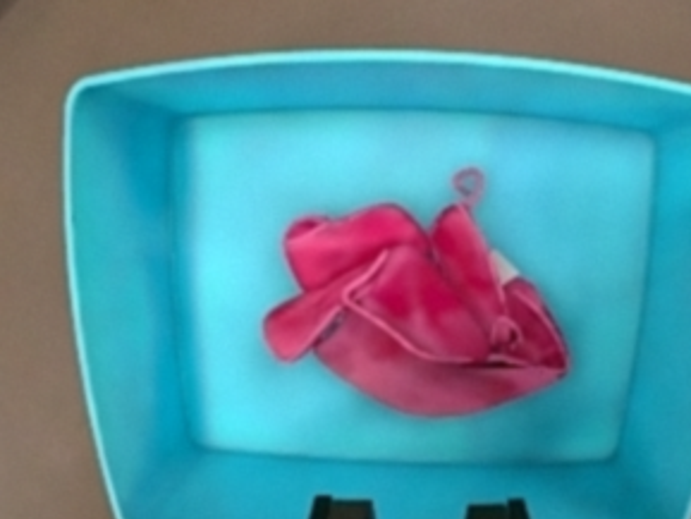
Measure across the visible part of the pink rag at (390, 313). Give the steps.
True size ~ 14.7 cm
Opposite edges: (270, 349), (516, 277)
Apparent size = sqrt((516 - 270)**2 + (349 - 277)**2) = 256 px
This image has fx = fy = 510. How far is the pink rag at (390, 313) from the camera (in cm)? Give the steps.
Distance from the camera = focal length * true size / apparent size = 510 * 14.7 / 256 = 29.3 cm
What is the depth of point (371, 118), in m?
0.274
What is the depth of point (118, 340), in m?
0.240
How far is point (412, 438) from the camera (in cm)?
32.6
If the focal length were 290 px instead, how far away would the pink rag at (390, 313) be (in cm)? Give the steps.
Distance from the camera = focal length * true size / apparent size = 290 * 14.7 / 256 = 16.7 cm
